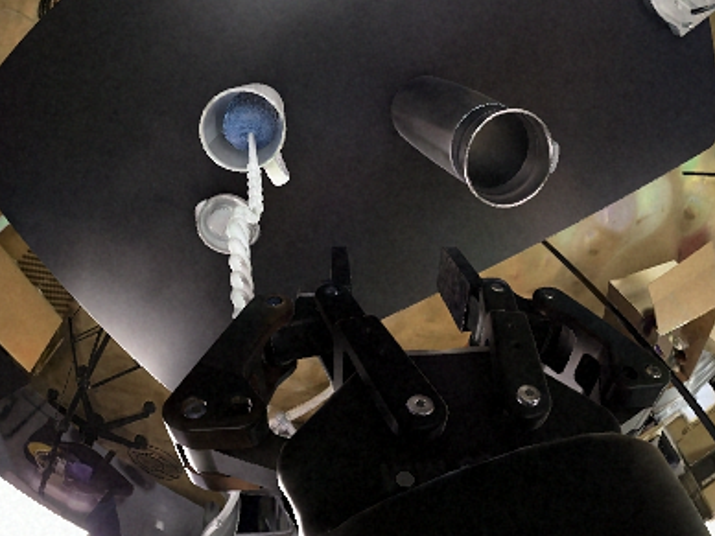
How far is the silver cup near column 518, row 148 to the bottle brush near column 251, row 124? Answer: 10.5 inches
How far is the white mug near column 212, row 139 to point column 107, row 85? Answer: 8.1 inches
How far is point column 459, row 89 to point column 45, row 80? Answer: 20.8 inches
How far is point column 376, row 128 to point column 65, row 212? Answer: 18.8 inches
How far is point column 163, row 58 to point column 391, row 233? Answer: 15.7 inches
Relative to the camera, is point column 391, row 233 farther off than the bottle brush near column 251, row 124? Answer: yes
